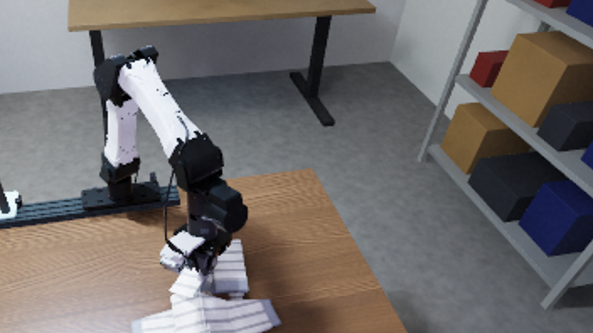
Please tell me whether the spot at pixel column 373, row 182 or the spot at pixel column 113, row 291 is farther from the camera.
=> The spot at pixel column 373, row 182.
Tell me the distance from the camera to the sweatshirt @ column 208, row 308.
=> 921 mm.
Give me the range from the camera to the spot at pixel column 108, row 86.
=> 860 mm.
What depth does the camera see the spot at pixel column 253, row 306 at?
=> 986 mm.
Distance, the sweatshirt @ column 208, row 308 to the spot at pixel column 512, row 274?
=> 1700 mm.
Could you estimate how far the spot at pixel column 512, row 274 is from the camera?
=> 2197 mm.
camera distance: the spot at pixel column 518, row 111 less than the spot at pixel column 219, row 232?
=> No.
